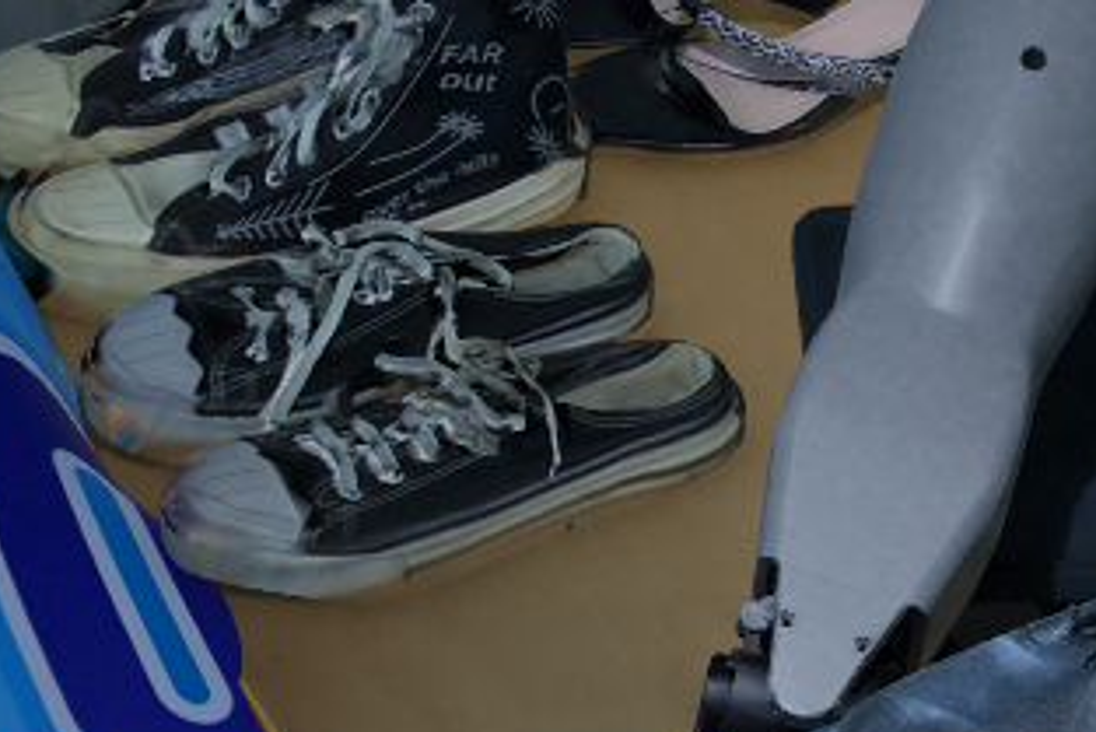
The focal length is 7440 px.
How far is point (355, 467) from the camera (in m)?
3.229
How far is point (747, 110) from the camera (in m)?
3.471
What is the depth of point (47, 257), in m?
3.345
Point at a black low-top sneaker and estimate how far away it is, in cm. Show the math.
Position in the image: (246, 506)
Edge pixels: (175, 562), (710, 351)
Span in pixels = sqrt((710 - 175)^2 + (562 - 351)^2) = 575 px
Physical span ≈ 26.2 cm
Distance from the camera = focal length * physical span / span in pixels = 7440 * 26.2 / 575 = 339.0 cm
